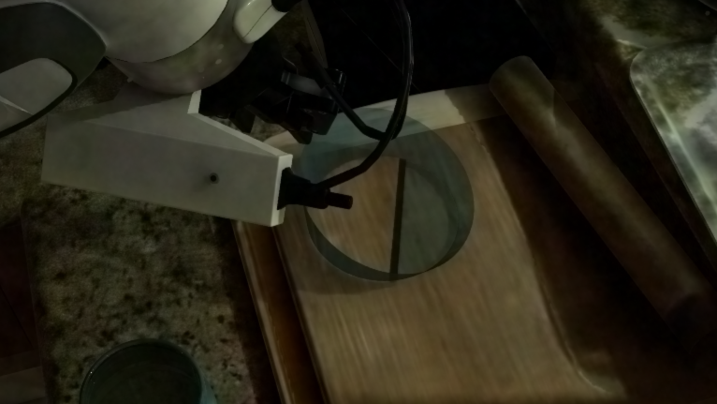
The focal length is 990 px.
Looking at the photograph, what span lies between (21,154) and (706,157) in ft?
1.814

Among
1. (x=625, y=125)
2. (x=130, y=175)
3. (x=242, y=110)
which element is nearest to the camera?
(x=130, y=175)

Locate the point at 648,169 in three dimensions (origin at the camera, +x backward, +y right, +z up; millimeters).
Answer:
(-821, 241, 27)

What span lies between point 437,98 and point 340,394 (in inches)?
11.20

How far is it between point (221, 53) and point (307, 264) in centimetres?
27.7

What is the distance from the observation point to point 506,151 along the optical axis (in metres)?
0.814

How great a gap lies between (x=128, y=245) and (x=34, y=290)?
0.260ft

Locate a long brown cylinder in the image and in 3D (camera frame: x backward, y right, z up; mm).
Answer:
(657,250), at (-709, 215, -35)

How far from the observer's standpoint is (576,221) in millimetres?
775

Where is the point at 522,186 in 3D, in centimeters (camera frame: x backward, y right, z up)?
(-79.4, 13.2, 1.3)

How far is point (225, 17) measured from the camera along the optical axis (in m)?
0.481

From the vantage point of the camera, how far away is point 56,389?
0.721m

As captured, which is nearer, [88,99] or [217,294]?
[217,294]

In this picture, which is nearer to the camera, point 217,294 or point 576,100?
point 217,294

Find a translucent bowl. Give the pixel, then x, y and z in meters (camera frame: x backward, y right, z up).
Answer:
(427, 223), at (-0.771, 0.054, -0.017)

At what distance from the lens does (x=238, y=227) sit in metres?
0.787

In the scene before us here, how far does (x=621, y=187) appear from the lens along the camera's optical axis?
0.742 m

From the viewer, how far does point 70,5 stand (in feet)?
1.357

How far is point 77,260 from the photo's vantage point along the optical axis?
78.5 centimetres
